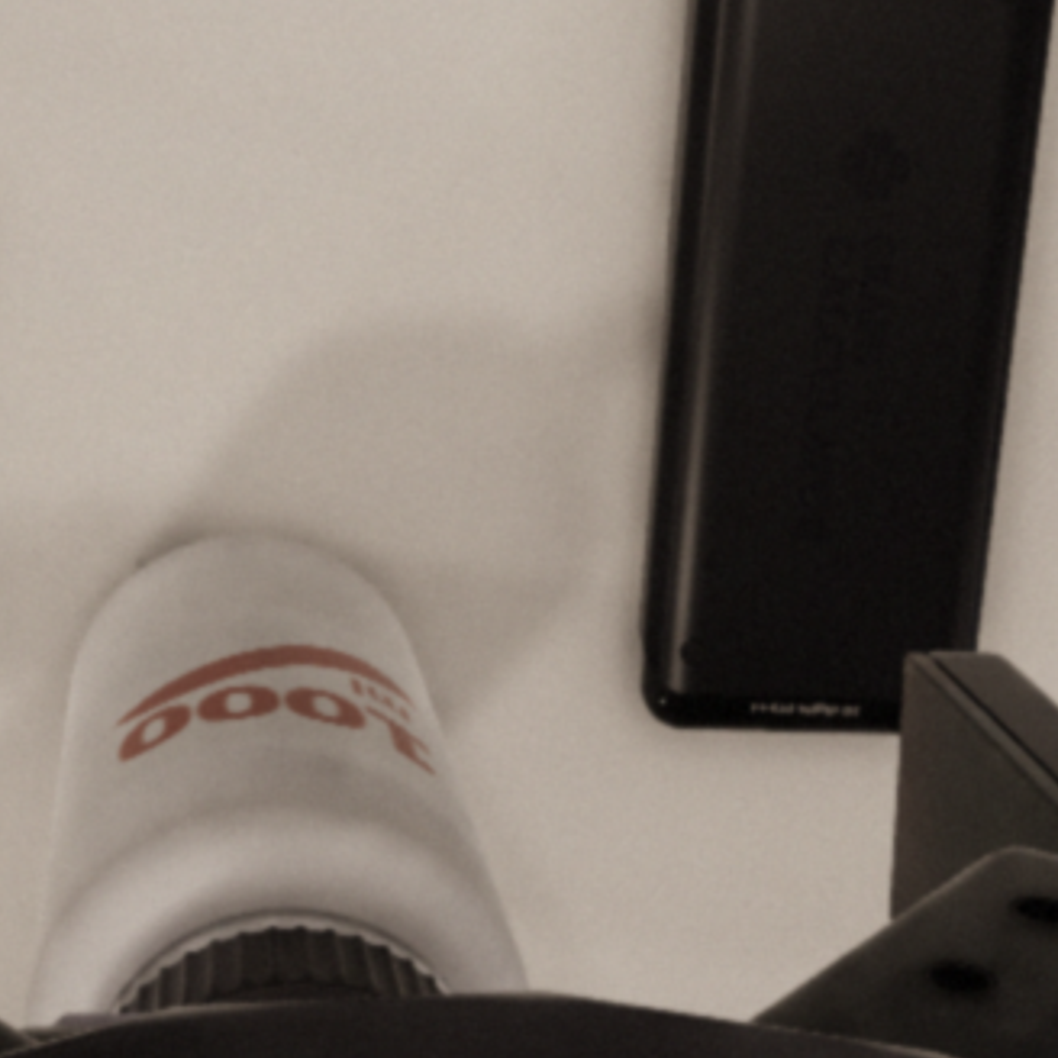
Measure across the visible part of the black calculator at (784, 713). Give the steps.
Real size ~ 6.8 cm
Endpoints: (638, 684), (891, 735)
Size in pixels = sqrt((891 - 638)**2 + (735 - 684)**2) = 258 px
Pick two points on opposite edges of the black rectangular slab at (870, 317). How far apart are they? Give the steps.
Real size ~ 8.6 cm
Endpoints: (664, 300), (1015, 329)
Size in pixels = sqrt((1015 - 664)**2 + (329 - 300)**2) = 352 px
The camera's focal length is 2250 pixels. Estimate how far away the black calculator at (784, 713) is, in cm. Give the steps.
Distance = focal length * real size / size in pixels = 2250 * 6.8 / 258 = 59.3 cm
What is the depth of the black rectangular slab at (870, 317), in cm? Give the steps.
Distance = focal length * real size / size in pixels = 2250 * 8.6 / 352 = 55.0 cm
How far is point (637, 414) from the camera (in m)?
0.570
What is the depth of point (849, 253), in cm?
54.1
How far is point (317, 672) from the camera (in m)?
0.462
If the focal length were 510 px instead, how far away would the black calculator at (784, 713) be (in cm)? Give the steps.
Distance = focal length * real size / size in pixels = 510 * 6.8 / 258 = 13.4 cm
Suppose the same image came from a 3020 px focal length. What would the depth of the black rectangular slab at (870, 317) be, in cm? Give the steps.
Distance = focal length * real size / size in pixels = 3020 * 8.6 / 352 = 73.8 cm
